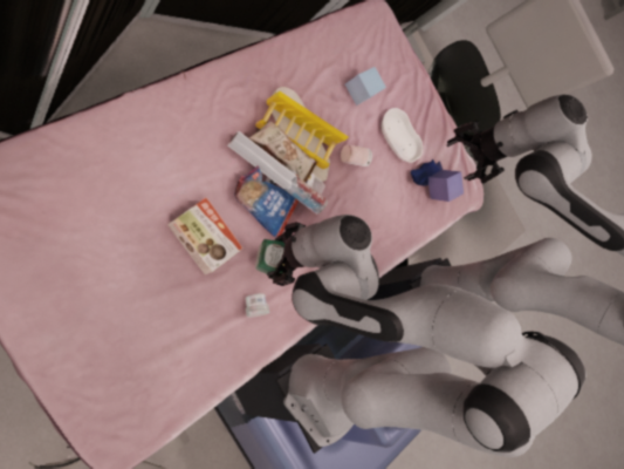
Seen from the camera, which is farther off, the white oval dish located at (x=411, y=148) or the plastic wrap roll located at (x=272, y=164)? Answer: the white oval dish
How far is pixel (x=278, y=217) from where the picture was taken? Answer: approximately 1.52 m
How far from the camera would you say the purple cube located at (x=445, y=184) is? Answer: approximately 1.76 m
